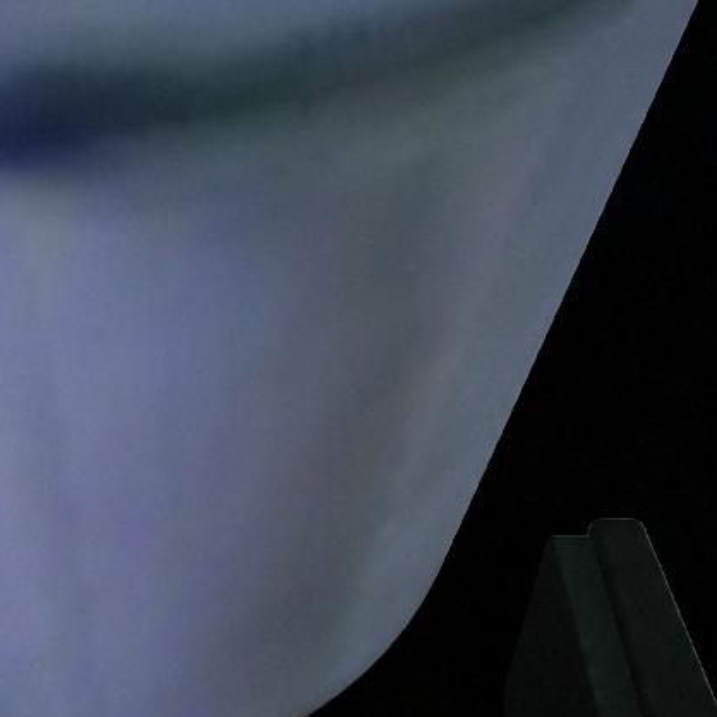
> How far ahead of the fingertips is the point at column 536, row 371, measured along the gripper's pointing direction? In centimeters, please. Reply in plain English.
Along the tool axis, the point at column 536, row 371 sits beyond the tool tip by 3.8 centimeters.
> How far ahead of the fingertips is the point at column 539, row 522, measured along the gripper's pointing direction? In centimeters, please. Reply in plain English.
Along the tool axis, the point at column 539, row 522 sits beyond the tool tip by 2.1 centimeters.
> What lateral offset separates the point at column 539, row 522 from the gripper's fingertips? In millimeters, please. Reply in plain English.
The lateral shift required before the jaws line up with the point at column 539, row 522 is 44 millimeters to the right.
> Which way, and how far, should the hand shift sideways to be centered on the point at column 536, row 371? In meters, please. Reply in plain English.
The arm's lateral step to align the jaws with the point at column 536, row 371 is 0.046 meters to the right.
